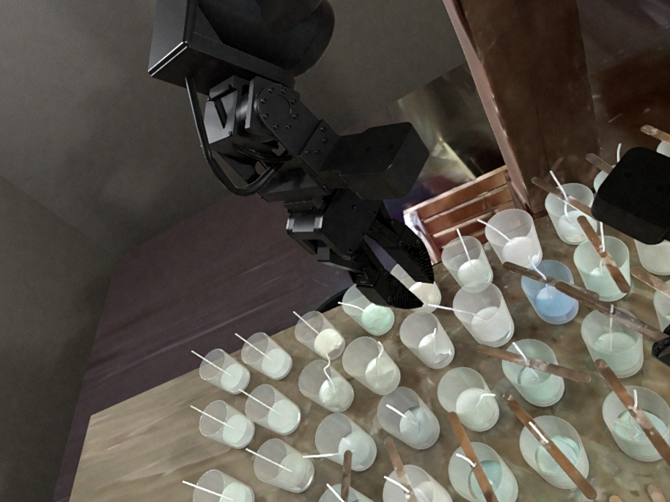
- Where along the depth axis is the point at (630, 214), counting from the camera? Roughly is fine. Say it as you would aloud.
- thirty-one centimetres
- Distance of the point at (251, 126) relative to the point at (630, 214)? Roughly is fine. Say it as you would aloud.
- twenty-six centimetres
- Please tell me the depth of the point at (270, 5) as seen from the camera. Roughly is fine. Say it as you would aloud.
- thirty-six centimetres
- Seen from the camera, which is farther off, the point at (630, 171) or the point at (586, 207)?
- the point at (586, 207)
